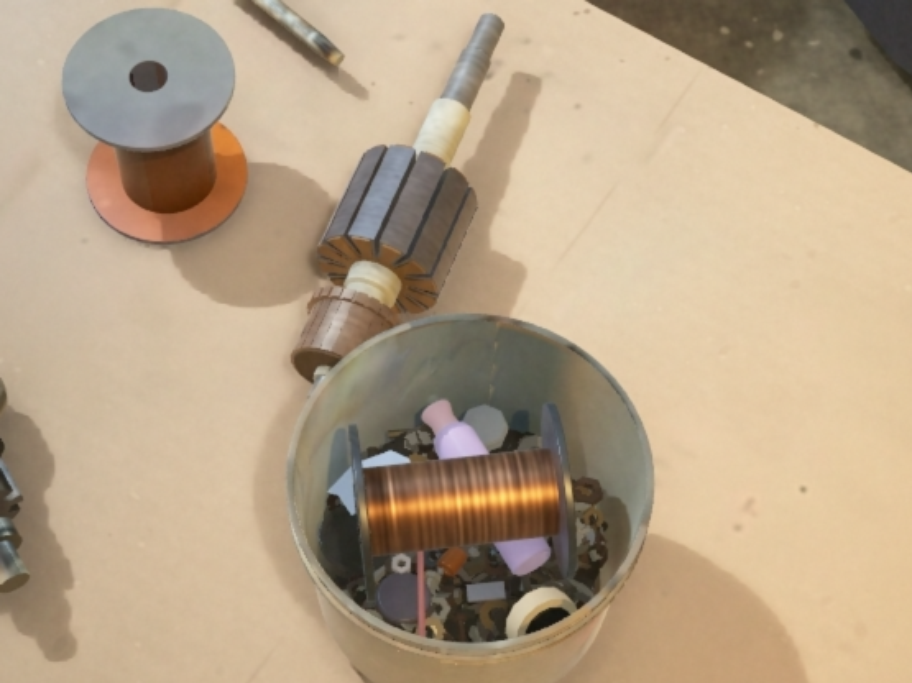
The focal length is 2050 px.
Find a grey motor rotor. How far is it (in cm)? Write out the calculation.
Position in the image: (378, 233)
Endpoints: (348, 183), (466, 234)
Apparent size = √((466 - 348)² + (234 - 183)²) = 129 px
Physical size ≈ 4.5 cm
Depth = focal length × physical size / apparent size = 2050 × 4.5 / 129 = 71.5 cm
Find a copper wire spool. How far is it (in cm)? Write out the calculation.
Position in the image: (408, 499)
Endpoints: (355, 513), (573, 489)
Apparent size = √((573 - 355)² + (513 - 489)²) = 219 px
Physical size ≈ 6.5 cm
Depth = focal length × physical size / apparent size = 2050 × 6.5 / 219 = 60.8 cm
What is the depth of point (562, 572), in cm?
64.0
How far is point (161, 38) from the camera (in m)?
0.71
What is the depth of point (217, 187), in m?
0.76
